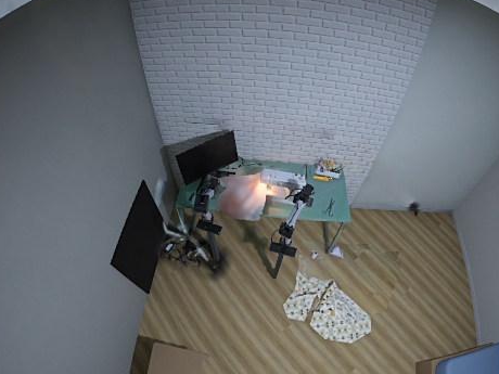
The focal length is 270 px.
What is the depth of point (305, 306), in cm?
229.7
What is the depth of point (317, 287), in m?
2.446
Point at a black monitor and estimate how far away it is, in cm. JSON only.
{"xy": [219, 155], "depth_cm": 230.7}
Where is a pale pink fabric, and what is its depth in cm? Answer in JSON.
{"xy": [235, 204], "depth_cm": 223.8}
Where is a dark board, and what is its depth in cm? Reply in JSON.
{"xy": [143, 226], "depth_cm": 226.0}
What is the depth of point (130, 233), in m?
2.009
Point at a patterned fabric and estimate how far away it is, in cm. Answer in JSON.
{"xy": [350, 321], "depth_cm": 217.8}
